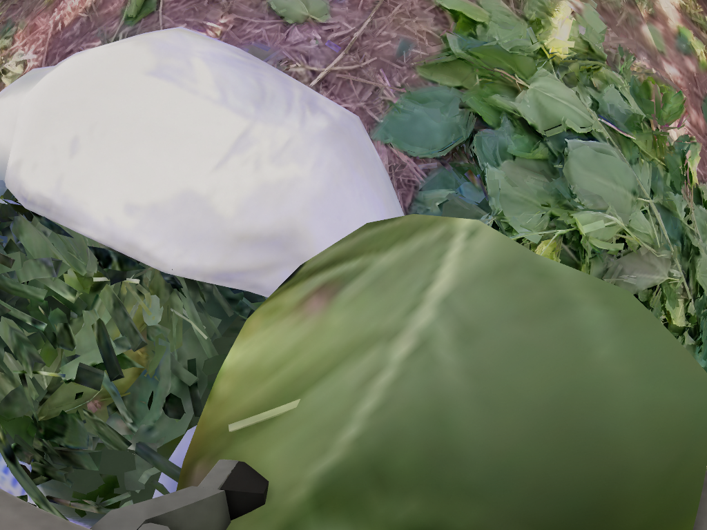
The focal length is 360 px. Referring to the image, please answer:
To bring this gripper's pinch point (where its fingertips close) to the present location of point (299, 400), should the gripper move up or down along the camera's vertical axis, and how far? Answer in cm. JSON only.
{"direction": "up", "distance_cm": 2.2}

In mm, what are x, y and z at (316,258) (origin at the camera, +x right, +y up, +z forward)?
(-14, 3, 140)

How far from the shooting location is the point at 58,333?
119mm

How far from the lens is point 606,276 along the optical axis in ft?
1.711

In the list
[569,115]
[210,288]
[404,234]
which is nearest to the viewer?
[404,234]

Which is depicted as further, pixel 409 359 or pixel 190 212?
pixel 190 212

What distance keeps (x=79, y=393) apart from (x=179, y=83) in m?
0.227

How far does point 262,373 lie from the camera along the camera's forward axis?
3.91 inches

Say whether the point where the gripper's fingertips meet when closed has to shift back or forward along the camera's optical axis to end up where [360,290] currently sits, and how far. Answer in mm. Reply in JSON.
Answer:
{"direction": "forward", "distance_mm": 28}

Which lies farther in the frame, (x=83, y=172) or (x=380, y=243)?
(x=83, y=172)

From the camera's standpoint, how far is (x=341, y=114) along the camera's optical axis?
24.7cm

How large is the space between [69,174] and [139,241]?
59 millimetres

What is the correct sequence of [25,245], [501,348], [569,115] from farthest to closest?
[569,115] > [25,245] > [501,348]

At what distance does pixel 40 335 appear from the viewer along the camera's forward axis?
0.548ft

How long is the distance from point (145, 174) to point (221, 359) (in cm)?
12.7

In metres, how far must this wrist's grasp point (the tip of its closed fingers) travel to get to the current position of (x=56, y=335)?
0.139

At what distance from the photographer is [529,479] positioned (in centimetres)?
3.8

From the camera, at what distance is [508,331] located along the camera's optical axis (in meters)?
0.063

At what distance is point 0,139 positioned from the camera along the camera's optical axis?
147 mm

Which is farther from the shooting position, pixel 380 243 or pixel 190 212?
pixel 190 212

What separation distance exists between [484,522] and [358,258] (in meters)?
0.092

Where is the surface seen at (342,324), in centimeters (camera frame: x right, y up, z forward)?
(-0.3, -1.6, 9.9)

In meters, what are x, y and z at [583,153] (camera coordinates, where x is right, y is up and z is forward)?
(0.375, 0.182, 0.490)

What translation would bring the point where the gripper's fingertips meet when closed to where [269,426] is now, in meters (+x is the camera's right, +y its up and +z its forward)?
(-0.022, 0.015, 0.002)

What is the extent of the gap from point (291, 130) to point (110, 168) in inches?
4.52

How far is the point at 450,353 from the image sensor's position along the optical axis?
0.225 feet

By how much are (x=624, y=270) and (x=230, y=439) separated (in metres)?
0.662
